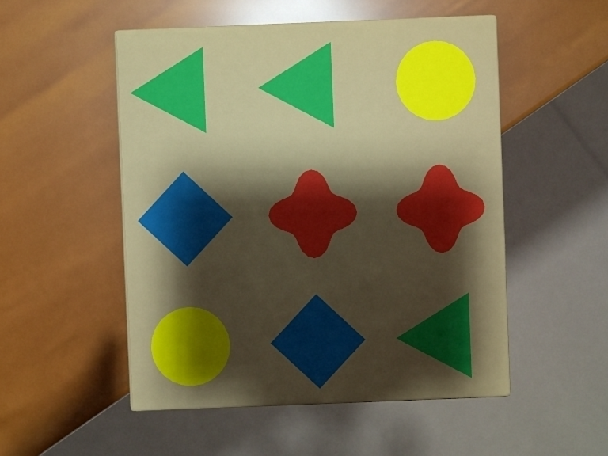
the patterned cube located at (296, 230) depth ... 4.1 in.
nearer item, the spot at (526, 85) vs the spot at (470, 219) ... The spot at (470, 219).
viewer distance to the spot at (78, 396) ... 6.3 in.
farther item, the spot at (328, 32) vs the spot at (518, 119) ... The spot at (518, 119).
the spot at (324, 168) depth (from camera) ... 4.1 in.
